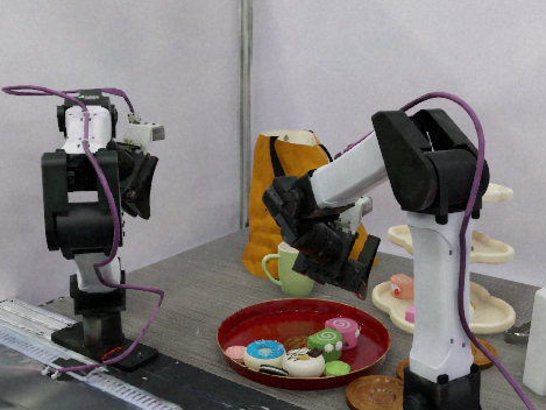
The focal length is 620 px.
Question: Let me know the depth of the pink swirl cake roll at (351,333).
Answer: 107.3 centimetres

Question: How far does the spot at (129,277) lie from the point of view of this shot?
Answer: 140.4 centimetres

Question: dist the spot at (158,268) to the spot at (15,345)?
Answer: 41.3 centimetres

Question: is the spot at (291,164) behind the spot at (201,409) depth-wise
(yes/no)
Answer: Yes

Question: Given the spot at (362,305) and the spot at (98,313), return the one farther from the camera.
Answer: The spot at (362,305)

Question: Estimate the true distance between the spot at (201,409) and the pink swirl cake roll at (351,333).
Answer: 30.1 centimetres

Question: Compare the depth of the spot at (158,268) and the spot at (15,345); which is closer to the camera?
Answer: The spot at (15,345)

